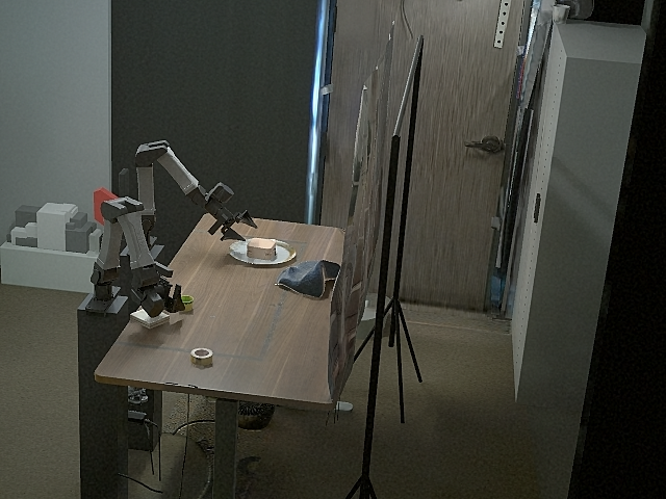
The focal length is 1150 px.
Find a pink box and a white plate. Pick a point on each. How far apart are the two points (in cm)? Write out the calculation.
Pink box: at (258, 248), depth ≈ 445.4 cm
White plate: at (288, 252), depth ≈ 455.0 cm
Difference in the image plane ≈ 11.4 cm
Depth difference = 455.0 - 445.4 = 9.6 cm
Straight-line distance = √(difference in the image plane² + depth difference²) = √(11.4² + 9.6²) = 14.9 cm
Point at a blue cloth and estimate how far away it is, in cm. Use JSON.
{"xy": [310, 284], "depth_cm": 416.4}
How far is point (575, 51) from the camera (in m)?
4.818
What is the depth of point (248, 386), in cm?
354.2
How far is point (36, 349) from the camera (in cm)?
549.9
